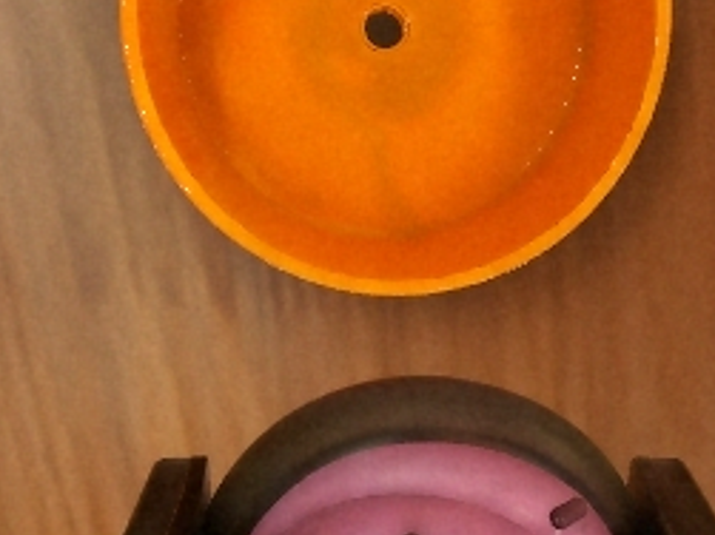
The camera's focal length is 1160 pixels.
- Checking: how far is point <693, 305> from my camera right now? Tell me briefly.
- It's 23.2 centimetres away.
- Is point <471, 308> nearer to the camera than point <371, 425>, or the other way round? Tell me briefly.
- Point <371, 425>, by the look of it.
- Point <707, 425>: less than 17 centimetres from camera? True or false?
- False.
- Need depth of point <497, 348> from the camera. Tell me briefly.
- Approximately 23.5 centimetres.
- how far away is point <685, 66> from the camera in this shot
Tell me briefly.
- I'd say 22.0 centimetres.
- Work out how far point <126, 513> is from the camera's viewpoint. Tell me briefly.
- 24.4 centimetres, roughly.
